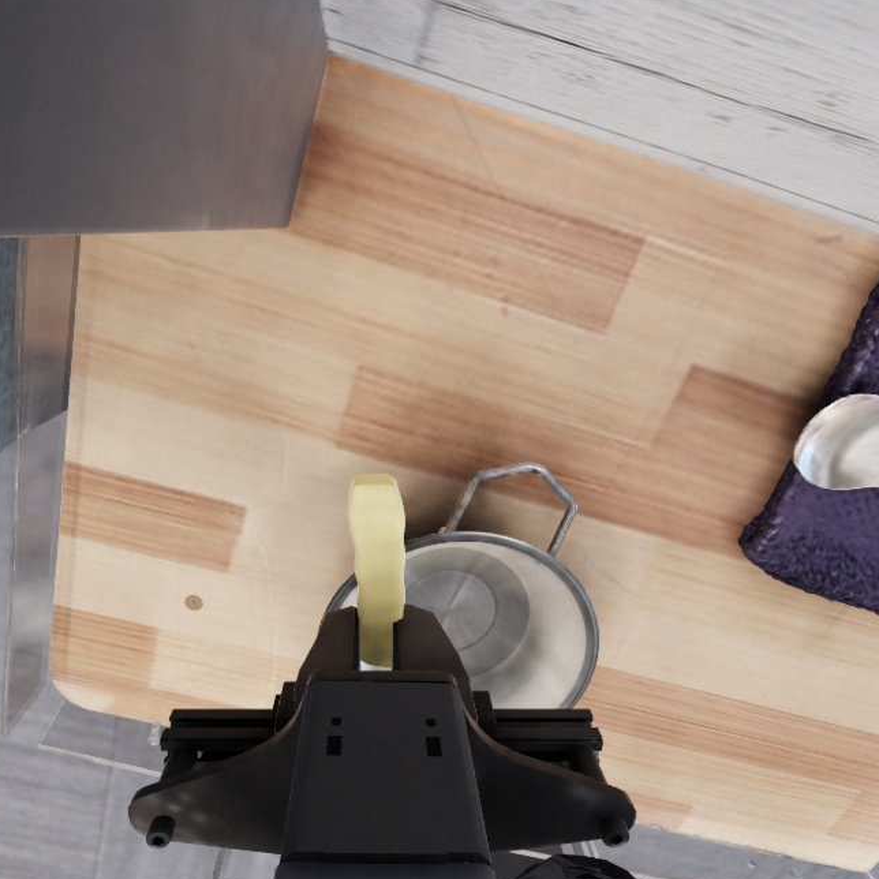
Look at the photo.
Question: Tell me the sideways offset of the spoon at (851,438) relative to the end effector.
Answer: Should be 15.2cm to the right.

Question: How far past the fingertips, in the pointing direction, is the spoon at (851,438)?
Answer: 3.9cm.

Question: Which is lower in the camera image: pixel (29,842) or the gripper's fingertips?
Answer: In the camera image, pixel (29,842) appears lower than the gripper's fingertips.

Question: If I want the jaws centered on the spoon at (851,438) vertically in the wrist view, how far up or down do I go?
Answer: Should be 5.0cm up.

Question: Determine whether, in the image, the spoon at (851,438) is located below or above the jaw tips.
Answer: The spoon at (851,438) appears above the jaw tips in the image.

